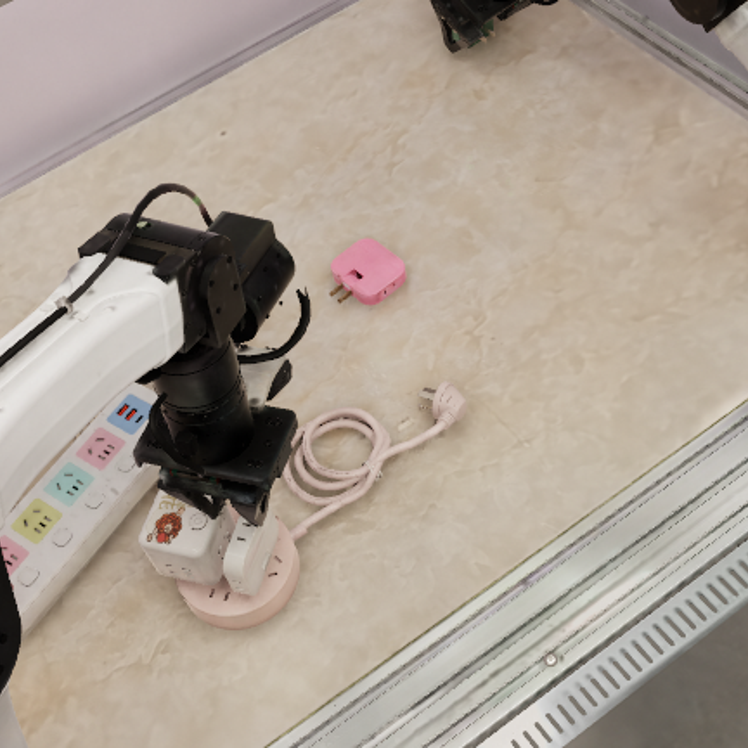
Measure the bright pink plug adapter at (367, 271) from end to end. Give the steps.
Real span ≈ 7.5 cm
Edges: (330, 269), (406, 274)
Span in the image = √((406 - 330)² + (274 - 269)²) = 76 px
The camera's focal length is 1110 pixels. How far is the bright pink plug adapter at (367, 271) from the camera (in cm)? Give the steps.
Distance = focal length · real span / span in the image = 1110 · 7.5 / 76 = 109.5 cm
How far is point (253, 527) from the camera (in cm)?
86.1
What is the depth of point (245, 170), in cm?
121.7
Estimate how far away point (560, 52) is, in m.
1.253
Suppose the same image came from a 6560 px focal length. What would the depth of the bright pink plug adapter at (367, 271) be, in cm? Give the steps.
Distance = focal length · real span / span in the image = 6560 · 7.5 / 76 = 647.4 cm
